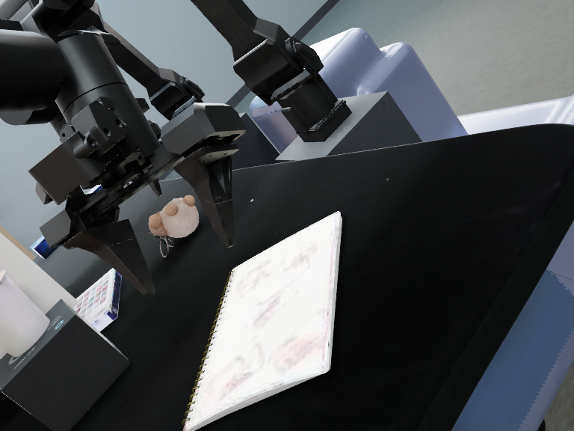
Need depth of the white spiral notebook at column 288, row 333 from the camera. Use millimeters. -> 500 mm, roughly.
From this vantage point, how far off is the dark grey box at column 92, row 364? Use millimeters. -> I'd estimate 655 mm.
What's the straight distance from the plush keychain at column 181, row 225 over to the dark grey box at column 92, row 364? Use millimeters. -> Just about 254 mm.
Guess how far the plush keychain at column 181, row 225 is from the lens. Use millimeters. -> The plush keychain at column 181, row 225 sits about 851 mm away.
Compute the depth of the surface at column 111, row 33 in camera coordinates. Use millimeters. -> Looks like 1089 mm.
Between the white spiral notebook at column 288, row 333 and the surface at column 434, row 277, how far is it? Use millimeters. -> They're about 133 mm apart.
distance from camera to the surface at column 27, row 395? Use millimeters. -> Roughly 624 mm.
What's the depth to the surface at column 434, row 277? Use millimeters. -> Roughly 446 mm from the viewpoint.
